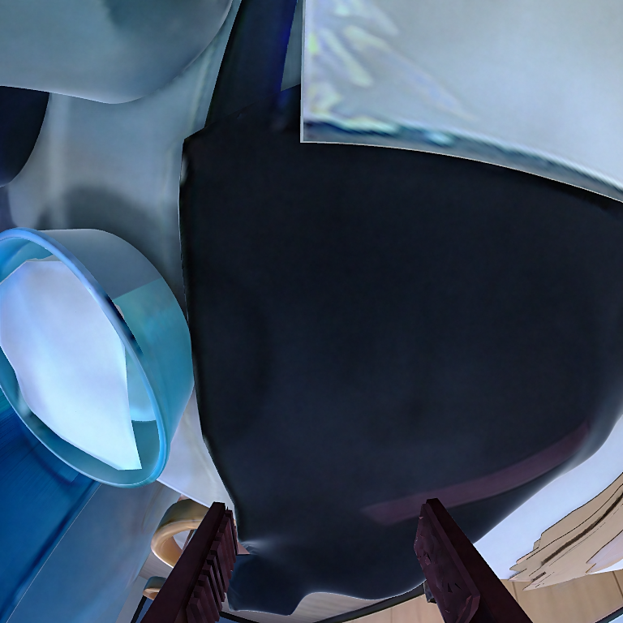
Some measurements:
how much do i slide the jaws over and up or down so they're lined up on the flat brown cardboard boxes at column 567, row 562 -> 314 millimetres to the right, 243 millimetres down
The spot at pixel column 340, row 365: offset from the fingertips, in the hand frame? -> 7 millimetres to the right, 48 millimetres up, 50 millimetres forward
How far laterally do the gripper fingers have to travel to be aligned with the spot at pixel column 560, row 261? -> 105 millimetres to the right
